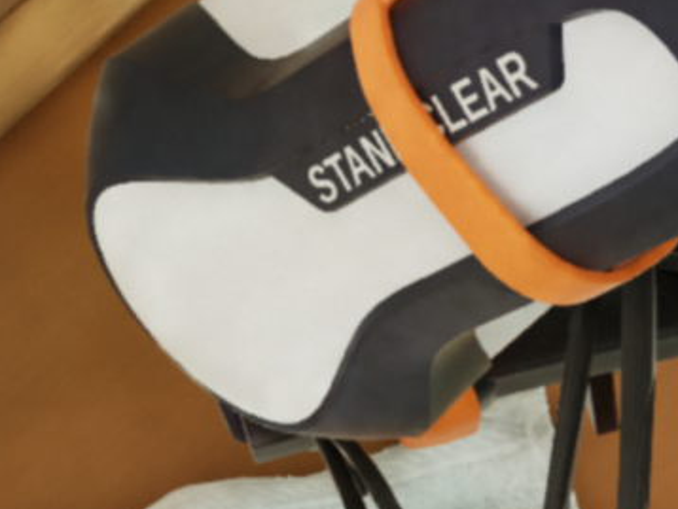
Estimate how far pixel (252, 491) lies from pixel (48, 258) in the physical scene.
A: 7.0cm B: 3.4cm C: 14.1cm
C
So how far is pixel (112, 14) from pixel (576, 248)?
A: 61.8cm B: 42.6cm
A
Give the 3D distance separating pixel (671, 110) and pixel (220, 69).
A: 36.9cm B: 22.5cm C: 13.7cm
C
